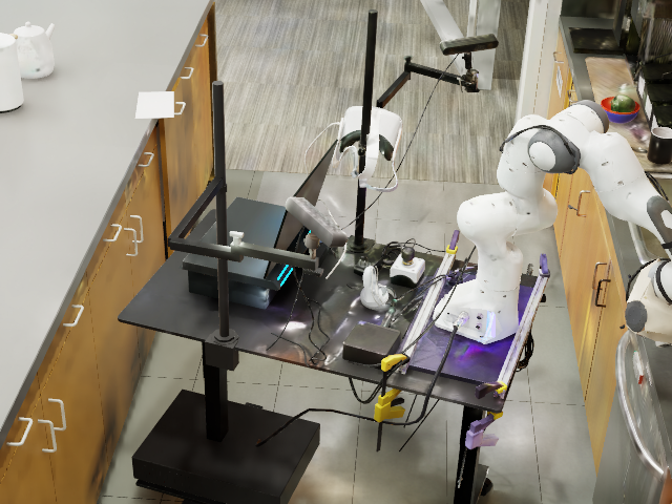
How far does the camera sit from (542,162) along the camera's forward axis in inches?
96.32

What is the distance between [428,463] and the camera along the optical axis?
3.73 m

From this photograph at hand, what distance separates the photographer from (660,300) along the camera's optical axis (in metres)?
2.50

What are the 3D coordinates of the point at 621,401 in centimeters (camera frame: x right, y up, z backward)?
(71.3, -37.4, -282.4)

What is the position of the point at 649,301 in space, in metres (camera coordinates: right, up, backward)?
(0.686, -0.109, -2.471)

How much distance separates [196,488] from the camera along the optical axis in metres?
3.39

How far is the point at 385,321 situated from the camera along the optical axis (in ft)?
9.60

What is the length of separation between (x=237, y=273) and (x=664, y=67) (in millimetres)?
2008

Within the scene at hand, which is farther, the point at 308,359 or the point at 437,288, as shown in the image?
the point at 437,288

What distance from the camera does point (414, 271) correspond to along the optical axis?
309.2cm

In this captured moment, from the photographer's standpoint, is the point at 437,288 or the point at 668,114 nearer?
the point at 437,288

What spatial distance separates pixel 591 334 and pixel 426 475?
2.372 ft

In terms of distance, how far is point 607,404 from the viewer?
135.12 inches

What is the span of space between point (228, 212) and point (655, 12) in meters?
1.84

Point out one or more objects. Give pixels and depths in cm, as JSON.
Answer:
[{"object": "cabinet door", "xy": [592, 247], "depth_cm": 384.5}, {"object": "white emergency stop box", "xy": [411, 272], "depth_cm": 309.0}]

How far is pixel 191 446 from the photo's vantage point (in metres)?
3.46

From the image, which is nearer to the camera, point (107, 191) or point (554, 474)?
point (107, 191)

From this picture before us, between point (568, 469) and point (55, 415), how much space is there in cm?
171.5
